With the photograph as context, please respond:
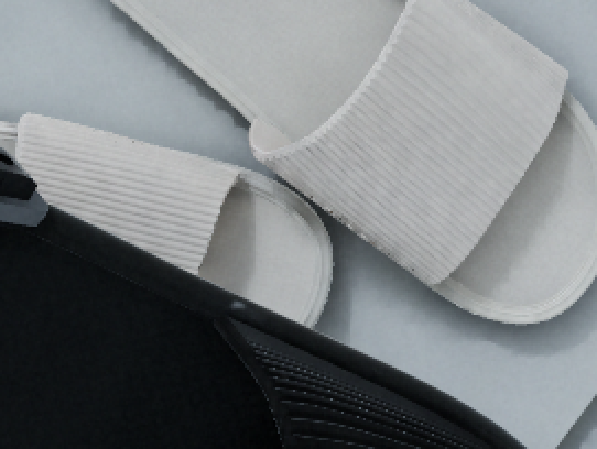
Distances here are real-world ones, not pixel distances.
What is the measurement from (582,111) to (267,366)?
182 millimetres

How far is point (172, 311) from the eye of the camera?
271mm

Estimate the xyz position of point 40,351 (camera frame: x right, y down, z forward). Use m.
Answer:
(-0.071, 0.035, 0.276)

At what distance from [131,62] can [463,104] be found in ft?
0.467

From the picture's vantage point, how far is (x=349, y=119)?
0.326m

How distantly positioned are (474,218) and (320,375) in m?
0.106

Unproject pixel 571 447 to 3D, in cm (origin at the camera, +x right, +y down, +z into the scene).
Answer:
(11.5, 9.4, 40.2)

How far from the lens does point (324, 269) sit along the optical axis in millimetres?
369

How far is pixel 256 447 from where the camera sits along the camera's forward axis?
0.288m

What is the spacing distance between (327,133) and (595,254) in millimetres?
117

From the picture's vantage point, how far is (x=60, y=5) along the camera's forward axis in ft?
1.298

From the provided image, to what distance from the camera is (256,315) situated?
0.273 meters

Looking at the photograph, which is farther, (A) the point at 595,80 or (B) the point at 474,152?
(A) the point at 595,80

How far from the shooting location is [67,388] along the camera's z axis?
0.280 metres

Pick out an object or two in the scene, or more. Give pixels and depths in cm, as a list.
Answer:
- white slipper [437, 108]: 33.2 cm

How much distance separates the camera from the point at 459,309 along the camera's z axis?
38.5cm
